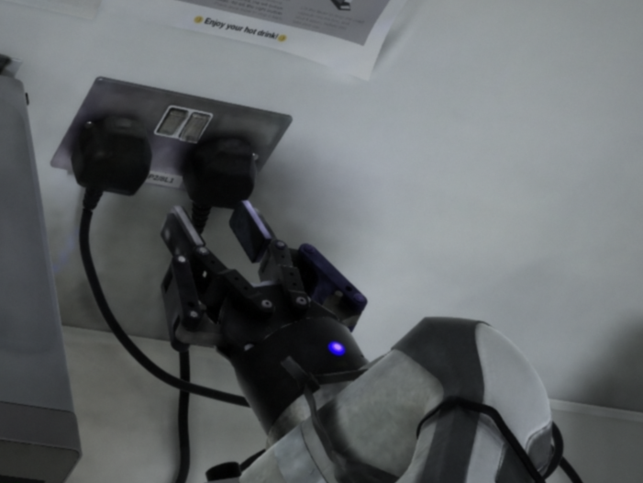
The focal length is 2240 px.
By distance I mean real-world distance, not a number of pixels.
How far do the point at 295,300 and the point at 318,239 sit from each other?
26.2 cm

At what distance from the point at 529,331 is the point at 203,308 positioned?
48.6cm

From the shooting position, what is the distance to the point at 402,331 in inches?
68.06

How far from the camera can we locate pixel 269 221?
1.60 m

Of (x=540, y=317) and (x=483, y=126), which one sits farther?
(x=540, y=317)

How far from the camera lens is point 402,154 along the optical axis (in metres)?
1.57

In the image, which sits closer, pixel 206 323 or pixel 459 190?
pixel 206 323

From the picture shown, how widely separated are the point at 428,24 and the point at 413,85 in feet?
0.19

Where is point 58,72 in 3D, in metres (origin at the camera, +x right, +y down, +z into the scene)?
(-0.170, -0.109, 1.443)

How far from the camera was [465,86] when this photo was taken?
153.5 centimetres

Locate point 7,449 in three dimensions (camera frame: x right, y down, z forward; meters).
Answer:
(-0.169, 0.112, 1.209)

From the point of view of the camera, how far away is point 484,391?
112.3 centimetres

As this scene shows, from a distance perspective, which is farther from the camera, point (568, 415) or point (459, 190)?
point (568, 415)

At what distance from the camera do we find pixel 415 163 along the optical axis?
1585 millimetres

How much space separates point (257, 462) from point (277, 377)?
12.2 centimetres

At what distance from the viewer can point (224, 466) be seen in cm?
136.0

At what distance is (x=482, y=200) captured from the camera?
1.63m
